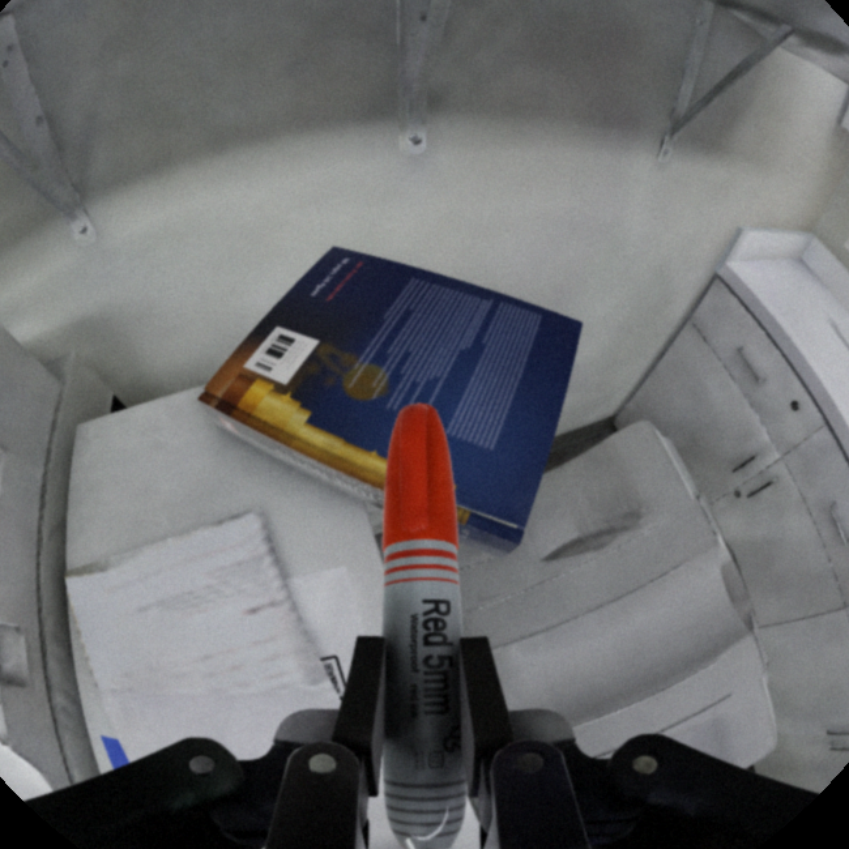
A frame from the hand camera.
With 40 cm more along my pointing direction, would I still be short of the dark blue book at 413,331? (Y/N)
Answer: N.
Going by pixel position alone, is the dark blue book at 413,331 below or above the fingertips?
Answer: Above.
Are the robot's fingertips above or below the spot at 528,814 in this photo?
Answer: Above.
